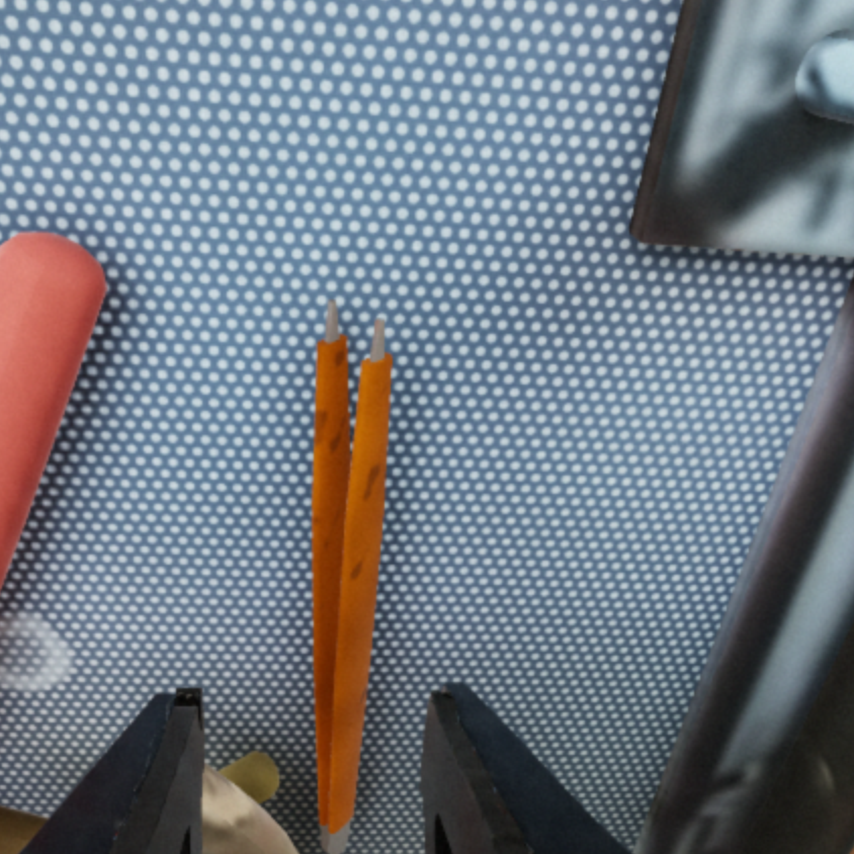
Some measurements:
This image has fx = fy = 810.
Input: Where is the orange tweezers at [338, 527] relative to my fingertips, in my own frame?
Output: To get to the orange tweezers at [338, 527]: 4 mm right, 11 mm up and 27 mm forward.
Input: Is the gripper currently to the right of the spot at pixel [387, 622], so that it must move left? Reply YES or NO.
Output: NO
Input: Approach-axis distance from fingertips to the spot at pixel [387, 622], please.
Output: About 31 mm.
